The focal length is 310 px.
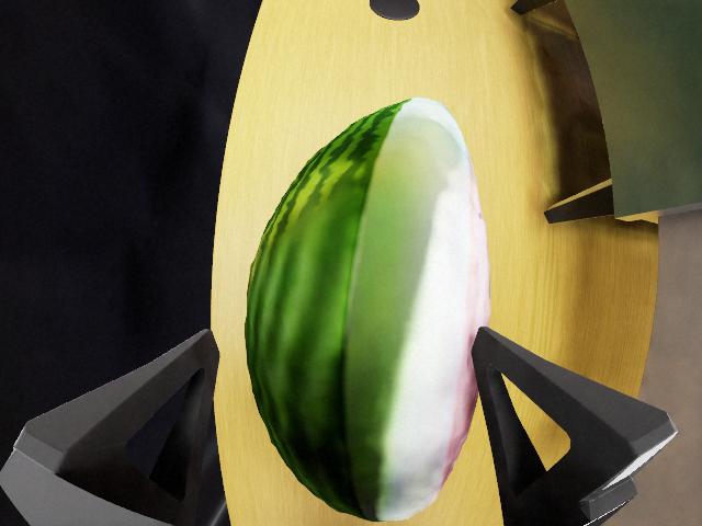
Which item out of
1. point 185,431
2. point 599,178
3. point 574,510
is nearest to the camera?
point 574,510

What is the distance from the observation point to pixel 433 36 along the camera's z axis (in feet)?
0.878

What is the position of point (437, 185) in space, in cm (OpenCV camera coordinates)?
(3.7, -3.3, 12.4)

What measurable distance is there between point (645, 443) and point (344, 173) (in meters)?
0.143

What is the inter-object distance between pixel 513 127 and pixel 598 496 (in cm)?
31.6

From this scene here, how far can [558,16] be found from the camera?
0.265m

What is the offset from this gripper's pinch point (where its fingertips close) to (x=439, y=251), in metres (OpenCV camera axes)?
(0.036, -0.034, 0.006)

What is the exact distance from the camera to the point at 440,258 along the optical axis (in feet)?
0.374

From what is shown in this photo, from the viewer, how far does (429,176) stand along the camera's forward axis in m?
0.126

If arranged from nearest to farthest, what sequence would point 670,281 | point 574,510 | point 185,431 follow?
point 574,510 < point 185,431 < point 670,281

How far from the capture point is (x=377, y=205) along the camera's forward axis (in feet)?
0.395

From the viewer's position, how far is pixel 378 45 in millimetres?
269

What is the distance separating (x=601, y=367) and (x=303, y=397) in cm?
34.8

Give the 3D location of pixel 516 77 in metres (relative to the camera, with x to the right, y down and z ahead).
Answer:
(0.184, -0.207, 0.265)

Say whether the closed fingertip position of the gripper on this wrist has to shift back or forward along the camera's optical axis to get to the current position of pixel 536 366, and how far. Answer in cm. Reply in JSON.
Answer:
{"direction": "back", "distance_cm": 3.8}

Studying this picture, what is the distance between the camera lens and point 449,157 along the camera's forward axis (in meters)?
0.138

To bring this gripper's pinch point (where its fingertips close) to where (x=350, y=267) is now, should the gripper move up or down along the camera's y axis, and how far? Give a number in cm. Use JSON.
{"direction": "up", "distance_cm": 2.8}

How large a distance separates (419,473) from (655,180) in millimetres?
198

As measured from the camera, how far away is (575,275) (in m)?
0.262

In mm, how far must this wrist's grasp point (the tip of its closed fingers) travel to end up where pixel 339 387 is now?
17

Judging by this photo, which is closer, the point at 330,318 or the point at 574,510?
the point at 574,510

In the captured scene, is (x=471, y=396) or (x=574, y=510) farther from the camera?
(x=471, y=396)

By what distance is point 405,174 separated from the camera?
12.6 centimetres

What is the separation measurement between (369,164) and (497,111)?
22.6 centimetres

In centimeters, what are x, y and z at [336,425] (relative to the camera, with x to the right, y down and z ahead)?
(-0.6, 6.6, 11.2)

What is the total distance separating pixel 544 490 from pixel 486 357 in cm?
5.2

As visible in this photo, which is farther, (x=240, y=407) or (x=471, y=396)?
(x=240, y=407)
